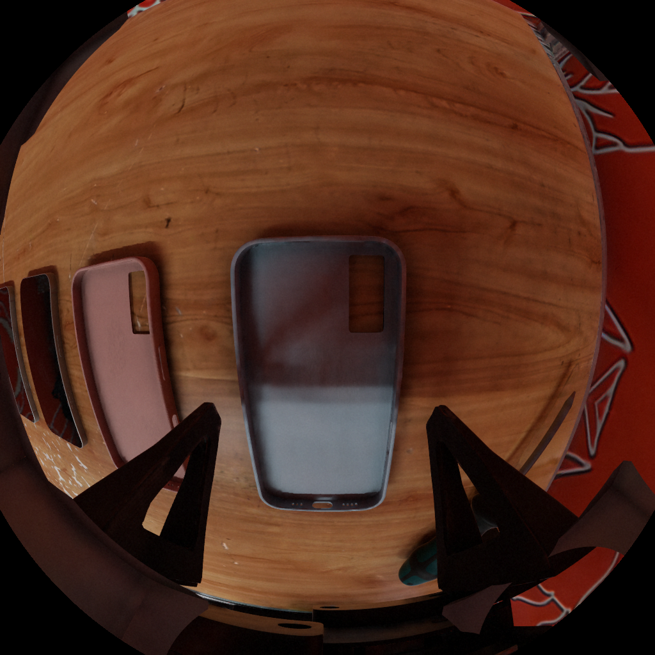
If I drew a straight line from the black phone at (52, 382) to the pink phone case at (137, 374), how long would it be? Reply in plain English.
~4.4 in
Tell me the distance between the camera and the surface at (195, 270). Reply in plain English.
About 4.5 in from the camera.
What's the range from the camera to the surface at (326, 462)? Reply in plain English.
The depth is 5.1 in.
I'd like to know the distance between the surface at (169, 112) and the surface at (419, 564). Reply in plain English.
It's about 13.8 in.
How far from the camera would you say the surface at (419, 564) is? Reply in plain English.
Approximately 5.0 in.
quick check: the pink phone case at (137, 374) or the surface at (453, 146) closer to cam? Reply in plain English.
The surface at (453, 146).
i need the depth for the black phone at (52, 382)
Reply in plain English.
Roughly 4.7 in.
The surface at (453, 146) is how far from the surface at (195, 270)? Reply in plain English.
Somewhere around 5.8 in.
